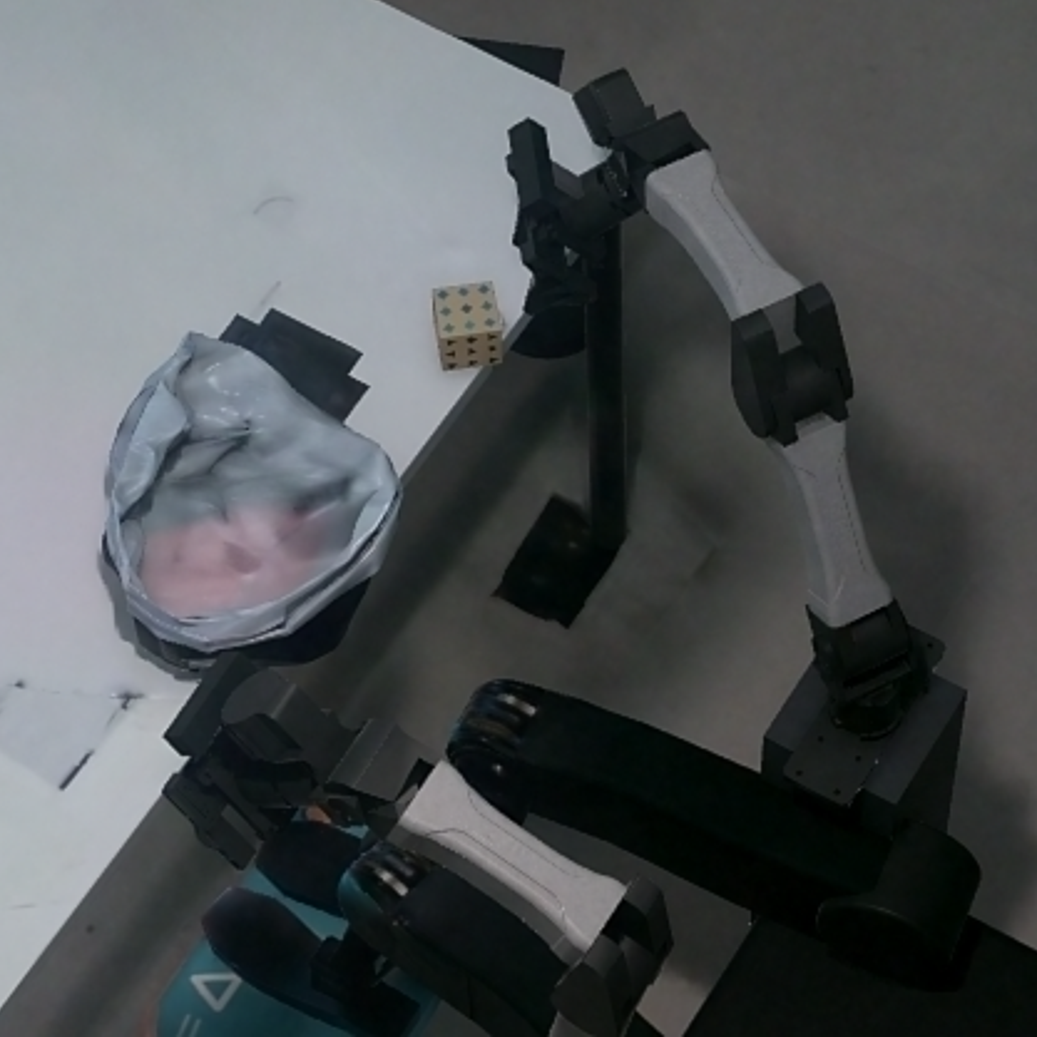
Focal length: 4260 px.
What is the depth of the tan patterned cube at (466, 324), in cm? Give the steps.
Actual span ≈ 7.9 cm
Opposite edges: (461, 286), (473, 367)
Apparent span = sqrt((473 - 461)^2 + (367 - 286)^2) = 82 px
Depth = focal length * actual span / apparent span = 4260 * 7.9 / 82 = 410.4 cm
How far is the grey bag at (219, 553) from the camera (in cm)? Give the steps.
Actual span ≈ 28.3 cm
Opposite edges: (164, 660), (301, 395)
Apparent span = sqrt((301 - 164)^2 + (660 - 395)^2) = 298 px
Depth = focal length * actual span / apparent span = 4260 * 28.3 / 298 = 404.6 cm
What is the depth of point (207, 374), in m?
3.94
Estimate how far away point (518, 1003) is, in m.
3.91
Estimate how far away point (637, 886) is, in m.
3.34
